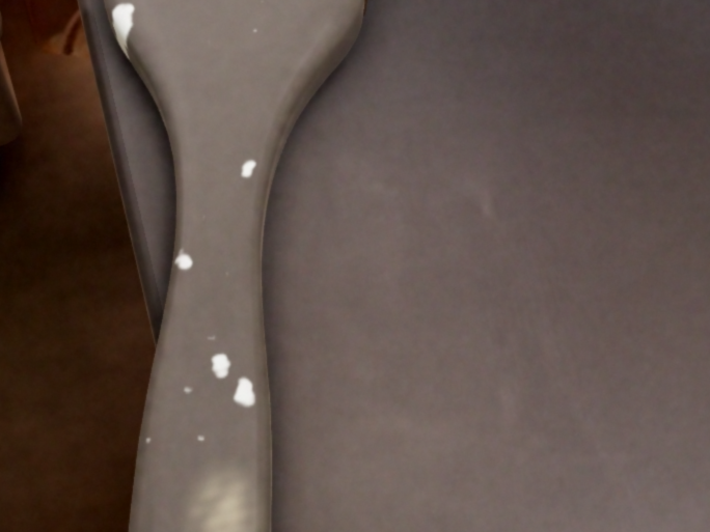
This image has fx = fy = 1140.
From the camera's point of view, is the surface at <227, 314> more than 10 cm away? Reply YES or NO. YES
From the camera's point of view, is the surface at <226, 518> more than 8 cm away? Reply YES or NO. YES
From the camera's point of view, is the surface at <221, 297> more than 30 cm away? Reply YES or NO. NO
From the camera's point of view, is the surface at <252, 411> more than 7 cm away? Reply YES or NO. YES
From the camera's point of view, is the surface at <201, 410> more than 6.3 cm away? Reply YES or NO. YES
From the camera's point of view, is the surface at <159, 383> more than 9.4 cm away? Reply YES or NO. YES
